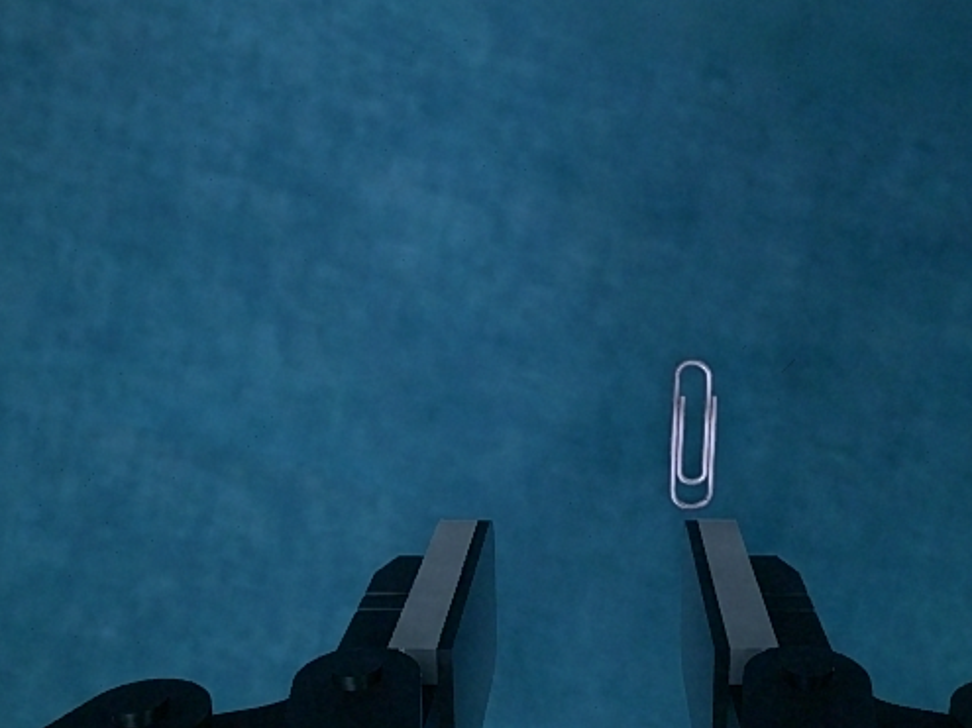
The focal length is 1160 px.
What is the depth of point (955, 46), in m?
0.200
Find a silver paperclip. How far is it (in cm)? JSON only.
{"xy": [707, 440], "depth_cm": 21.0}
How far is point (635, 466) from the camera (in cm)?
21.3
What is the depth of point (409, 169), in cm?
20.3
